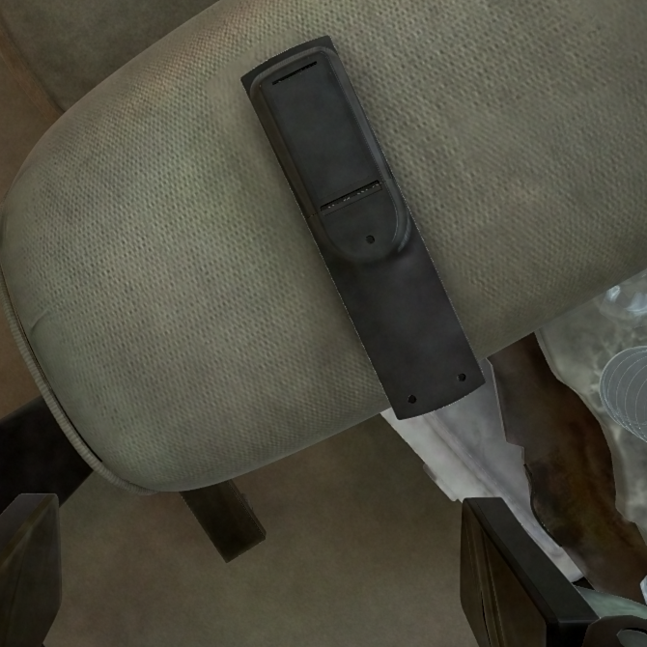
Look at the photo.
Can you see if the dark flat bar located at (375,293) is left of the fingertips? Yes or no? No
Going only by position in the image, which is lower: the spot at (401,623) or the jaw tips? The spot at (401,623)
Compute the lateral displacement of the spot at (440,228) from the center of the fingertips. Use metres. Right by 0.088 metres
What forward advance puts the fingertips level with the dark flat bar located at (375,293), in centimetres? About 20.3 centimetres
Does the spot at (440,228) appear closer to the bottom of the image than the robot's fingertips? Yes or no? No
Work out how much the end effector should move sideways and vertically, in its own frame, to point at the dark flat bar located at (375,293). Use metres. Right by 0.052 metres / up by 0.018 metres
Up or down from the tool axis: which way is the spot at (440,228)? Up
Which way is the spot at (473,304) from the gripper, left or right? Right
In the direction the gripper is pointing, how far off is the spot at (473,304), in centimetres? About 22.7 centimetres
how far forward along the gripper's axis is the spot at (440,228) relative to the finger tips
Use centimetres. About 21.9 centimetres
